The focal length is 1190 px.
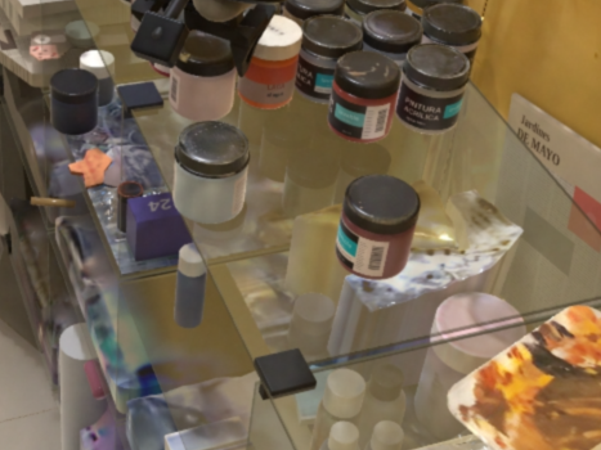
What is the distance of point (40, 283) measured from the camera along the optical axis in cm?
218.4

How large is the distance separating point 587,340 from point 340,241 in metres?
0.23

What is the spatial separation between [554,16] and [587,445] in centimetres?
47.8

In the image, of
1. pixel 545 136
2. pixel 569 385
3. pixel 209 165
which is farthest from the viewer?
pixel 545 136

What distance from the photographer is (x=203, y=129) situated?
111.0 centimetres

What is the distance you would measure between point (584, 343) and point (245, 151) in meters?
0.35

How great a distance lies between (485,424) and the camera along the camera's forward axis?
0.96 meters

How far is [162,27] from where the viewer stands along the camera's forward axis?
1093 millimetres

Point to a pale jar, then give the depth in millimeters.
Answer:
(211, 192), 1093 millimeters

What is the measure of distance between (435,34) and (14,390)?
123.0 centimetres

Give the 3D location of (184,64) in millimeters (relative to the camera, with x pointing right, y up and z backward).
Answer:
(-118, 163, -1200)

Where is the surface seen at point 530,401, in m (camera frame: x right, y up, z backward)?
(0.189, -0.146, -0.987)

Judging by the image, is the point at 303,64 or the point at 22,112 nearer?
the point at 303,64

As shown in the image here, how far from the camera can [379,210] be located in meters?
1.05

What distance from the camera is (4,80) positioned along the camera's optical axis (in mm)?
2101

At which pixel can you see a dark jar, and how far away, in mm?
(67, 94), 1588 mm

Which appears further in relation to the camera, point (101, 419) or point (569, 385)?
point (101, 419)

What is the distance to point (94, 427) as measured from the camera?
1942 mm

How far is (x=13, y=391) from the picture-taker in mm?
2186
